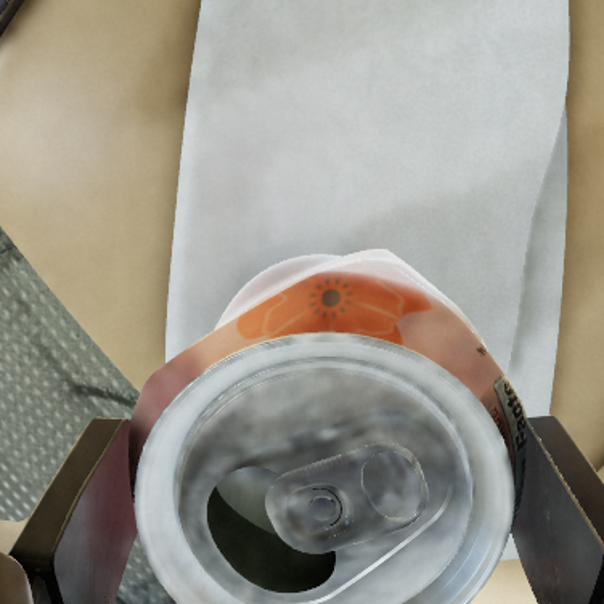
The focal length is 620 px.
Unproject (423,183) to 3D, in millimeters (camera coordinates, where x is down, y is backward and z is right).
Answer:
(-41, -208, 42)

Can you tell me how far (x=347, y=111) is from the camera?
0.670 feet

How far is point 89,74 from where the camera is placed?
205 mm

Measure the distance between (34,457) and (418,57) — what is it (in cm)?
106.7

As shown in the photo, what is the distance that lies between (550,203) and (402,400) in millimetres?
155

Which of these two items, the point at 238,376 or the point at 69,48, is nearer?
the point at 238,376

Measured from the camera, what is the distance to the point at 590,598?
0.214 feet

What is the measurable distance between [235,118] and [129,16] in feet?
0.187

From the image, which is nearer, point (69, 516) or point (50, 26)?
point (69, 516)

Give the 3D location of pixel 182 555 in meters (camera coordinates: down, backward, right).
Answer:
(0.039, -0.089, -0.018)

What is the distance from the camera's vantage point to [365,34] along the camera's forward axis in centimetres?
20.0

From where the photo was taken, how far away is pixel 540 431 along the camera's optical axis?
9.2 cm

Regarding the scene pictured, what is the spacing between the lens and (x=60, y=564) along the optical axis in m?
0.066

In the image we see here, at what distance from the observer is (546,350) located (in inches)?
8.61

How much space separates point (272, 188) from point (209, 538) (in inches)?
5.59

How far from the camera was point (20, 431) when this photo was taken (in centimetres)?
103.7
